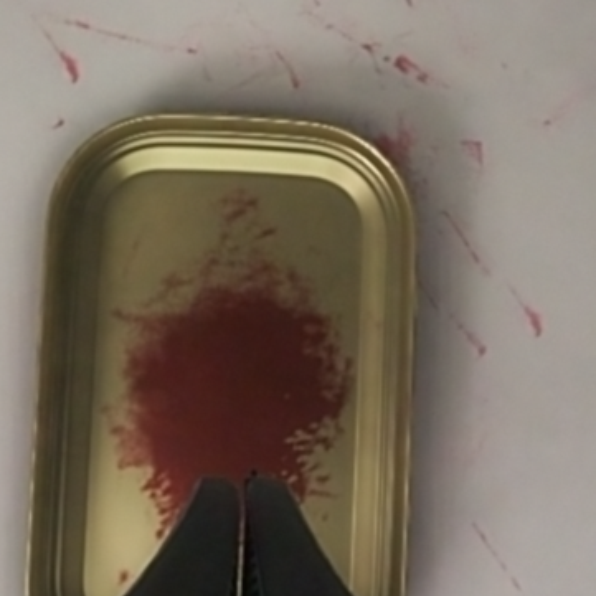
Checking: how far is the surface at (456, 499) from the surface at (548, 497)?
0.9 inches
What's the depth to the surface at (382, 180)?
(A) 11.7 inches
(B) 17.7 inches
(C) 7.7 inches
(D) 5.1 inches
C
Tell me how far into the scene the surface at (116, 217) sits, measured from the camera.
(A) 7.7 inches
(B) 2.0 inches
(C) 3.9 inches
A
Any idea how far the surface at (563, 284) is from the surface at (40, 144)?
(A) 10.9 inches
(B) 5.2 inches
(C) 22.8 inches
B
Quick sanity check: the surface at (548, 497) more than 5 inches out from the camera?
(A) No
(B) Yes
B
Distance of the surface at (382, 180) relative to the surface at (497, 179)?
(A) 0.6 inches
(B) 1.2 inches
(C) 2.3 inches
B
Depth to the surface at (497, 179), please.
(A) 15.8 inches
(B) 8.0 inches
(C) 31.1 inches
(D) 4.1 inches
B
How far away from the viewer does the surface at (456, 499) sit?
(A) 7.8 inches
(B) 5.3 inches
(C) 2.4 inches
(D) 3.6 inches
A
